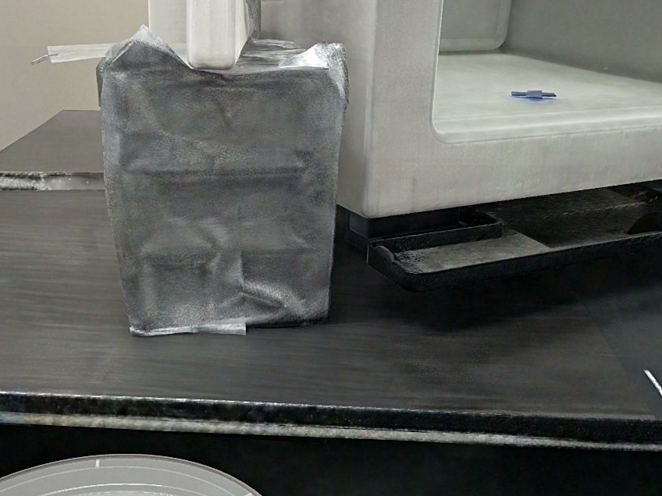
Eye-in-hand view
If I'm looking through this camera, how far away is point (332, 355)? 0.324 meters
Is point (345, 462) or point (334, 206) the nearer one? point (334, 206)
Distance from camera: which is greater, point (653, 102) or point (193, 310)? point (653, 102)
